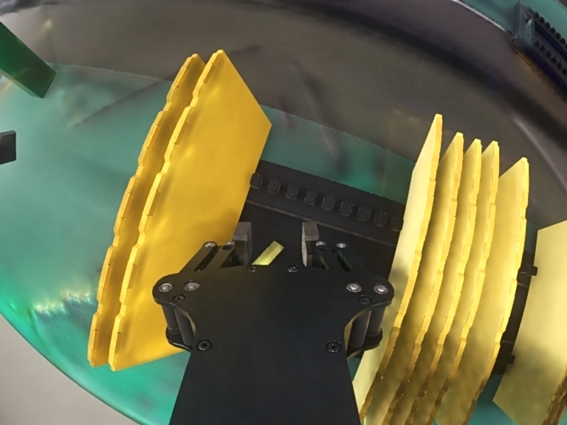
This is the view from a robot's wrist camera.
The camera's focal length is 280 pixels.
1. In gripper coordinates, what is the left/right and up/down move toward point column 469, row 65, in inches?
You'd move 10.9 in to the right and 6.5 in up.
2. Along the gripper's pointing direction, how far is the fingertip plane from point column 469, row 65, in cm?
It's 21.6 cm.
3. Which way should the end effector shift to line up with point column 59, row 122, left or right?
Point column 59, row 122? left.
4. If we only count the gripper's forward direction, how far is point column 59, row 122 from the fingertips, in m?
Roughly 0.172 m.
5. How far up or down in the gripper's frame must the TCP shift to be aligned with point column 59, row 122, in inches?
Move 3.5 in up.
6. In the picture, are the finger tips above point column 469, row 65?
No.
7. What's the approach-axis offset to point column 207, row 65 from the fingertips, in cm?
Approximately 3.3 cm.
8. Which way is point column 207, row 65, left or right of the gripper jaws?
Point column 207, row 65? left.
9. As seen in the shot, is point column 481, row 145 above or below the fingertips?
In the shot, point column 481, row 145 is above the fingertips.
